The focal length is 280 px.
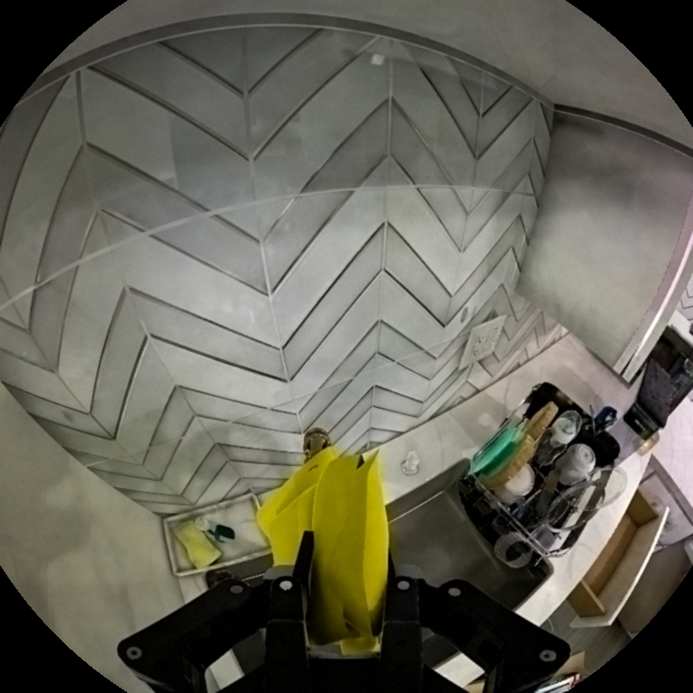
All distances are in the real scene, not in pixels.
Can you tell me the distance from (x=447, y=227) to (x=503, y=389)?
66.1cm

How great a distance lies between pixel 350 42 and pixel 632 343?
0.599 metres

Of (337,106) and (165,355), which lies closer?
(337,106)

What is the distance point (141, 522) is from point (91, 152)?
2.073 ft

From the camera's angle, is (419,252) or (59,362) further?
(419,252)

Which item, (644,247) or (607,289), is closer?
(644,247)

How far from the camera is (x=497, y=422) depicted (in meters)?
0.722

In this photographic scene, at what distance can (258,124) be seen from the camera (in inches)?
7.46

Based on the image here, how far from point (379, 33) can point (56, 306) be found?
1.415 ft

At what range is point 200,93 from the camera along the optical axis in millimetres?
147

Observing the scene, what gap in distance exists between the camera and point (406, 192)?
11.79 inches

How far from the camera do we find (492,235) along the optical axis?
41.1 cm

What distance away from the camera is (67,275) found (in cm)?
17.5

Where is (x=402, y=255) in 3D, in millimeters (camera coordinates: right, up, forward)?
(75, 121, 358)

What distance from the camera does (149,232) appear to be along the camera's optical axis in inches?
7.98

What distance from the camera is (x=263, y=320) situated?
32.5 cm

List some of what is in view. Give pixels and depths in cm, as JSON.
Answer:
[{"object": "yellow sponge", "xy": [200, 553], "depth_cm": 43.6}, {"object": "clear bottle", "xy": [553, 445], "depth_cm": 50.1}]

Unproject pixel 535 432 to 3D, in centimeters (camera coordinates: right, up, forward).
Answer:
(40.3, -18.4, 48.9)
